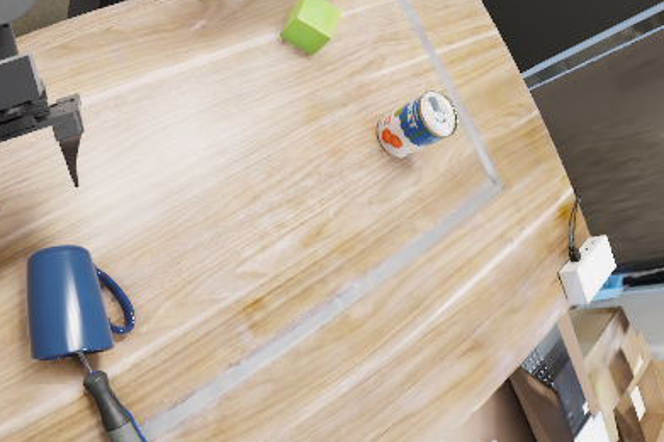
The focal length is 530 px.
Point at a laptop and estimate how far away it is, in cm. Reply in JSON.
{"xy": [566, 405], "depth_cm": 94.7}
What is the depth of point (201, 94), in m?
0.632
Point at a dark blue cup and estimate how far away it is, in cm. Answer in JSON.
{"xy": [55, 276], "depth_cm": 46.3}
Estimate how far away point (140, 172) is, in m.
0.586
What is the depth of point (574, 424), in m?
0.952
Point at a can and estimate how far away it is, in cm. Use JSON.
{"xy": [427, 123], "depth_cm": 63.6}
